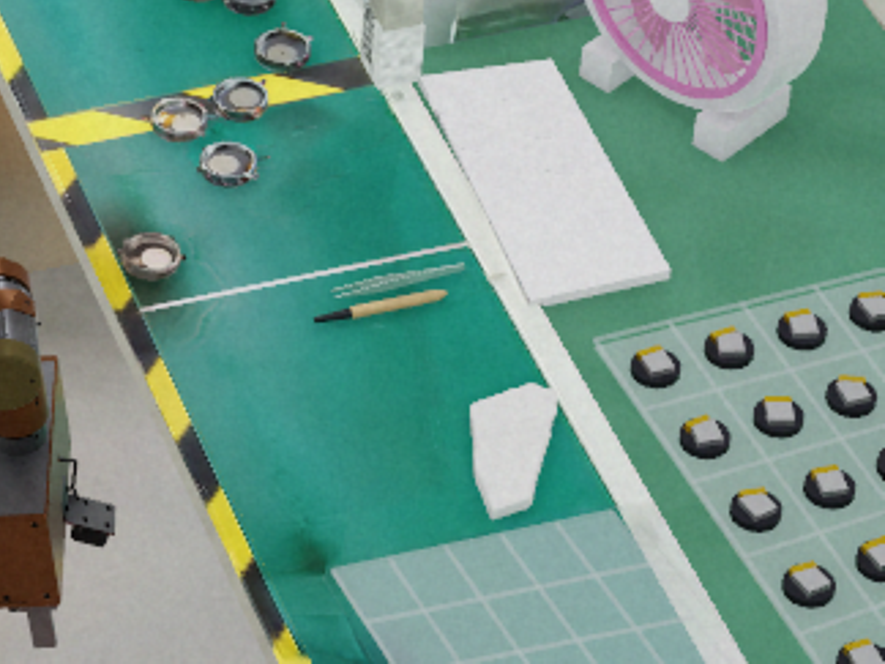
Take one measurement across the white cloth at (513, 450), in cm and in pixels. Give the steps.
Actual size ≈ 5.6 cm
Edge pixels: (473, 450), (545, 450)
Size in the image = 545 - 473 = 72 px
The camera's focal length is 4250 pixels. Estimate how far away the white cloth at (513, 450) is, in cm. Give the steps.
Depth = focal length * actual size / size in the image = 4250 * 5.6 / 72 = 330.6 cm
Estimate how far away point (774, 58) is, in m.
3.45
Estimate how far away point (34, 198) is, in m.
4.45
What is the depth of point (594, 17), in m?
3.59
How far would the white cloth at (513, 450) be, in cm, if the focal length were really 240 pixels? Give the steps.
Depth = focal length * actual size / size in the image = 240 * 5.6 / 72 = 18.7 cm
